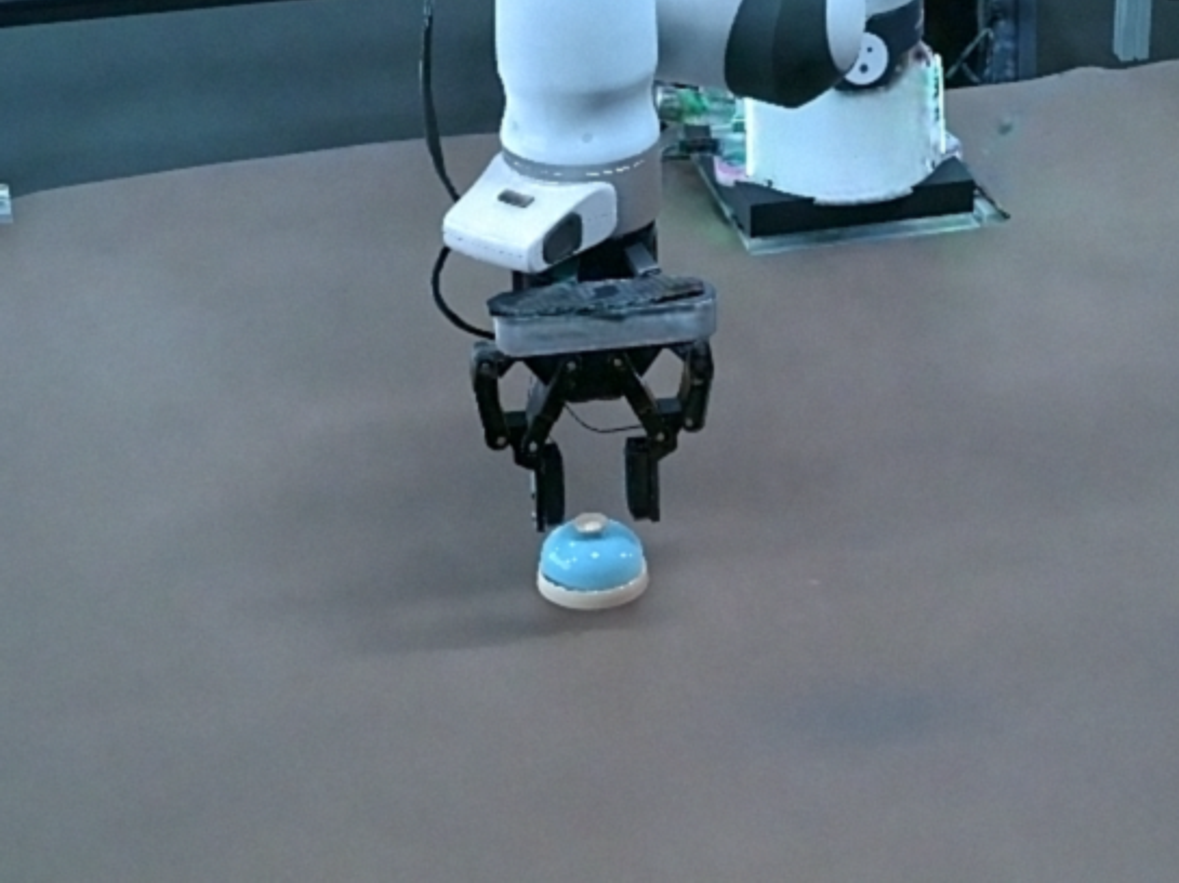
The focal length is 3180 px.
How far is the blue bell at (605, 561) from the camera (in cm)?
186.5
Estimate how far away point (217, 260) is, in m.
2.300
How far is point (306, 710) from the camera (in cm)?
177.5
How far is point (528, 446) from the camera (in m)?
1.832
